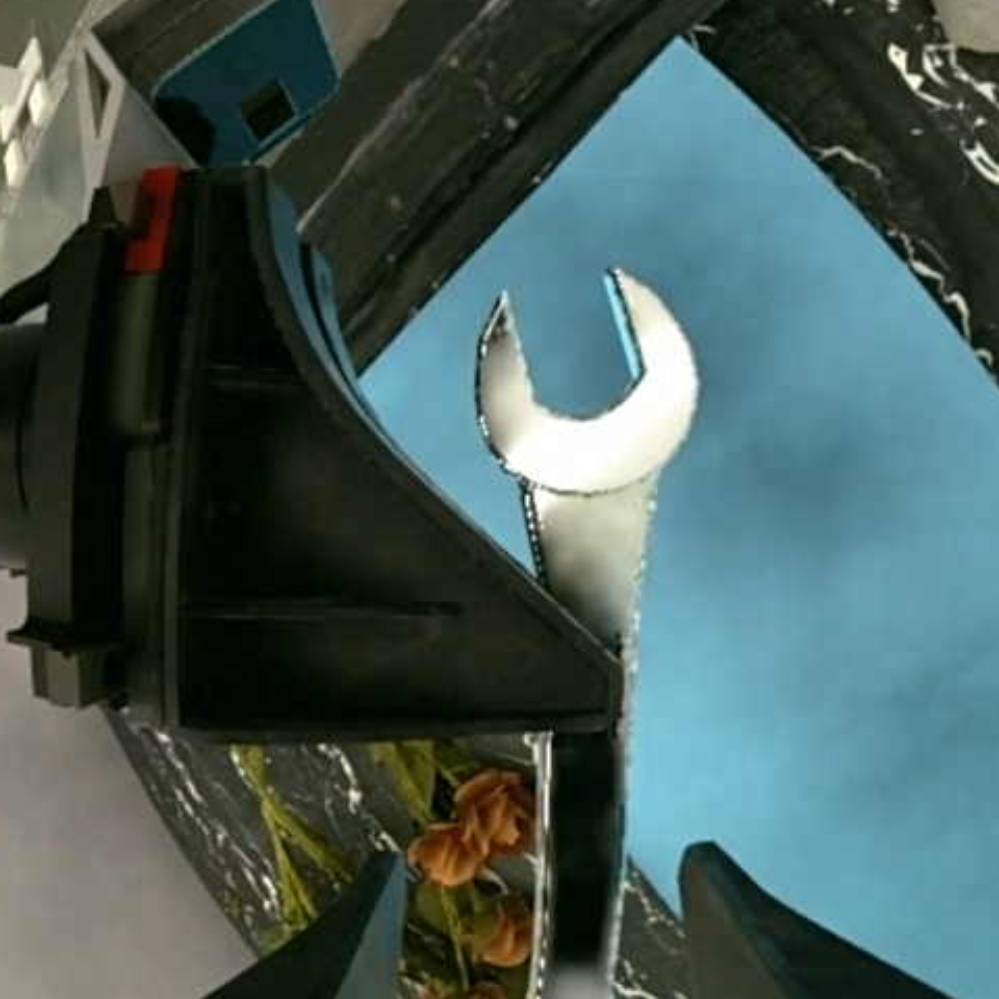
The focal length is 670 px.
How far off is the point at <881, 98> from the fingertips in each gripper direction? right: 0.15 m, up: 0.24 m, forward: 0.08 m
How far should you strafe to line up with the point at <279, 779>? left: 0.18 m
Let me know the depth of the point at <279, 779>. 0.43 m
